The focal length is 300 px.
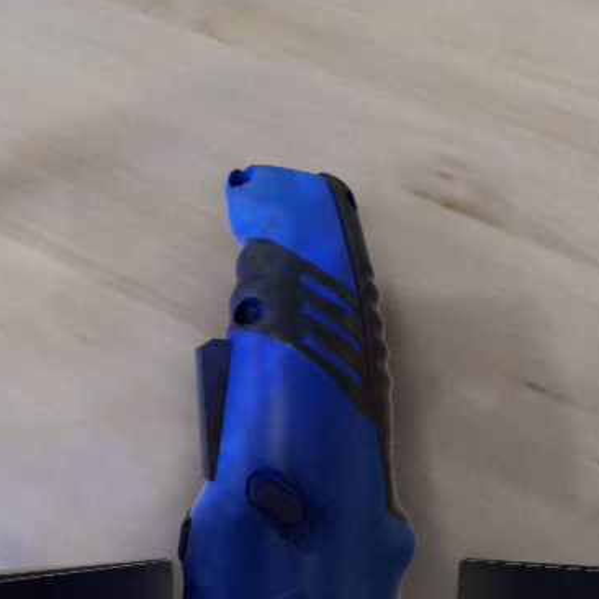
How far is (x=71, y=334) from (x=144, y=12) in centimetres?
17.6

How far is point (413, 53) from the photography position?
0.556 ft

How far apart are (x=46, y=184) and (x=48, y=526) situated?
13.0 centimetres

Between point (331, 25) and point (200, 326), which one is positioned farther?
point (331, 25)

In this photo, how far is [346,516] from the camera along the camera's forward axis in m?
0.06

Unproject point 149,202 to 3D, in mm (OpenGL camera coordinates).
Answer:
(-64, 39, -127)

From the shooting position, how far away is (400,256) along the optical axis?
4.94 inches

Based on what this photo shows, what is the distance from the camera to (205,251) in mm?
120

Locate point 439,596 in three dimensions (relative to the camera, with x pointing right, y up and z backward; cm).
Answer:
(4.1, -8.9, -8.4)

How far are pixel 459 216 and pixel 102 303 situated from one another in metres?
0.15

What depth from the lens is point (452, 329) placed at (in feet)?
0.38

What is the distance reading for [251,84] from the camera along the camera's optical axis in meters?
0.15

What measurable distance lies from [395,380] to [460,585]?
0.182ft

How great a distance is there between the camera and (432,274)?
12.4cm

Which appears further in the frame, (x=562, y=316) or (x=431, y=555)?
(x=562, y=316)

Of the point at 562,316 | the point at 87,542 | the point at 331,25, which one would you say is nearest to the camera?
the point at 87,542

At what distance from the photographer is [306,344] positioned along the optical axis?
0.233ft

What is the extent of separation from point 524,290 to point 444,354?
0.142 ft

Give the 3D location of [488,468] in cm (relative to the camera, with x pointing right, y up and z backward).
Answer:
(6.1, -5.7, -9.8)

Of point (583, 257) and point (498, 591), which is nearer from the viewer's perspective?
point (498, 591)

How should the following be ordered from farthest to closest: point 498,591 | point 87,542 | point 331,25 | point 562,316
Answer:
point 331,25 → point 562,316 → point 87,542 → point 498,591

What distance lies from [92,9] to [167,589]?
10.16 inches

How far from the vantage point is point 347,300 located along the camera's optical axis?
0.261 feet
